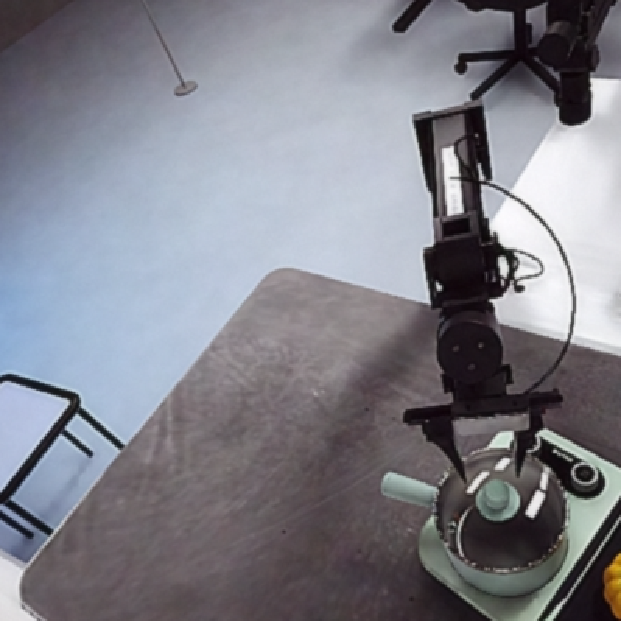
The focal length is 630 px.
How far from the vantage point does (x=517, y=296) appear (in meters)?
1.114

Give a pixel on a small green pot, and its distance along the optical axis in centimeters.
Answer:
(547, 567), 69.2 centimeters

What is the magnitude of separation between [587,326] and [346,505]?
0.496 m

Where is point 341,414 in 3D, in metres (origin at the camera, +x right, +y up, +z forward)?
(0.055, -0.180, 1.062)

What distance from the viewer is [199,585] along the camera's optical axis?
93.1 centimetres

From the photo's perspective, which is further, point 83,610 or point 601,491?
point 83,610

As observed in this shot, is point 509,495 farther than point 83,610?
No

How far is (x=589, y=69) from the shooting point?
127.2 cm

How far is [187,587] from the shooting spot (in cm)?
93.6

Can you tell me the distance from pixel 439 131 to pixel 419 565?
572 millimetres

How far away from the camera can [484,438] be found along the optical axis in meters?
0.949

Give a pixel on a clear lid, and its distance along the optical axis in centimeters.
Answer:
[467,514], 71.5 centimeters

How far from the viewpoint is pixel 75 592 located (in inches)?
38.97

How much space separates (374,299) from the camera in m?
1.221

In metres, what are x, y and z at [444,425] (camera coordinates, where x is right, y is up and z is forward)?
(0.146, -0.126, 0.669)

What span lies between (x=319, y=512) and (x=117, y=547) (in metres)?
0.341

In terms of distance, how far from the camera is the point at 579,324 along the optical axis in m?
1.033

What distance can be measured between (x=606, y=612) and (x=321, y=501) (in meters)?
0.429
